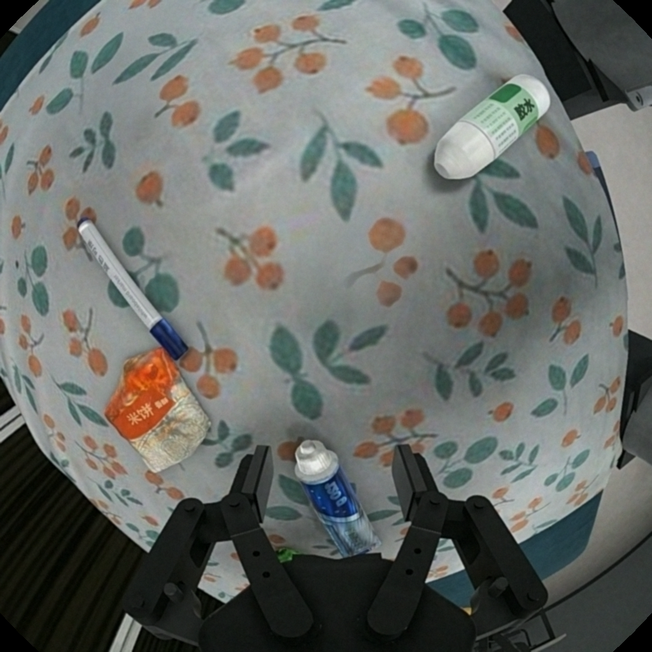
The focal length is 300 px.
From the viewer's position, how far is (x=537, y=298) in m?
0.20

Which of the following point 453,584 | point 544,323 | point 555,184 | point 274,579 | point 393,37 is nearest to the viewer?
point 274,579

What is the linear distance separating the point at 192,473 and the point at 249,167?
284mm

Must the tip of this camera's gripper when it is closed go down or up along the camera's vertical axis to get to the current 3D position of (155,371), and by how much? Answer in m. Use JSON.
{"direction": "up", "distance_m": 0.034}

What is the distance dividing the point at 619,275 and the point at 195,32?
44.0cm

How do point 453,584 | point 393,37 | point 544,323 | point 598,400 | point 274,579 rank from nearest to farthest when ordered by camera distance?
1. point 274,579
2. point 393,37
3. point 544,323
4. point 598,400
5. point 453,584

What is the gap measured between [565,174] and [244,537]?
31.4 cm

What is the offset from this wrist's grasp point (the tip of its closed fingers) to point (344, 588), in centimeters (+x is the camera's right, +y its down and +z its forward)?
(0.2, 1.1, -8.0)

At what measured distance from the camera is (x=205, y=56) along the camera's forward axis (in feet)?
0.49

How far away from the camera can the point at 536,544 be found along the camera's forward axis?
1.053 ft

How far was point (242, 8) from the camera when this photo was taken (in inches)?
5.31

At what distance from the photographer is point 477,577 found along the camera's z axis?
76 millimetres

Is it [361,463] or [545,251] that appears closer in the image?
[545,251]

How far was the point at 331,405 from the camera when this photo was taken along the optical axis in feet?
0.76

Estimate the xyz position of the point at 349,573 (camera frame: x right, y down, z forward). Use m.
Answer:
(0.008, 0.080, 0.074)

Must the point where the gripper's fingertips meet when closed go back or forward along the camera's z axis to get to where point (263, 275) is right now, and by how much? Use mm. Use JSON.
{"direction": "forward", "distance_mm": 54}

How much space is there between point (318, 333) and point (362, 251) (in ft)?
0.21

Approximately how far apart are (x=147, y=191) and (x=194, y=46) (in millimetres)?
128

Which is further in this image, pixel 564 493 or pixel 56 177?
pixel 564 493

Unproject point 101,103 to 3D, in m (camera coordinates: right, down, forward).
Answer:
(-0.195, -0.194, 0.156)

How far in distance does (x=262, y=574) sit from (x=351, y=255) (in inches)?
7.16

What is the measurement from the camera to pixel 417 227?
19.0 centimetres

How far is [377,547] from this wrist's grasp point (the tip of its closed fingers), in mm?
255

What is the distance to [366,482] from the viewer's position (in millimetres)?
256

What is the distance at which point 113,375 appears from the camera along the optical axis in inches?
9.01

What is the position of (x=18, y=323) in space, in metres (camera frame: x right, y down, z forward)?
(-0.358, -0.003, 0.217)

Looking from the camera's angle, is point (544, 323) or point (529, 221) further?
point (544, 323)
